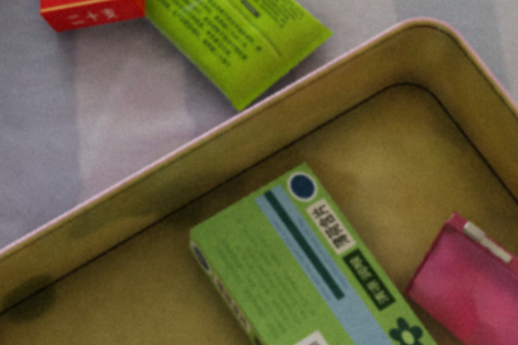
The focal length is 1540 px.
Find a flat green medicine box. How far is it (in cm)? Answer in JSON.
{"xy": [354, 338], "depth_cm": 73.4}
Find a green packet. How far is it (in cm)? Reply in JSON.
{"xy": [256, 29], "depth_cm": 81.7}
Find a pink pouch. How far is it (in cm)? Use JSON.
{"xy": [509, 308], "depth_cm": 72.8}
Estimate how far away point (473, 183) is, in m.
0.80
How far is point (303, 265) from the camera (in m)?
0.75
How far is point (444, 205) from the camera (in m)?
0.80
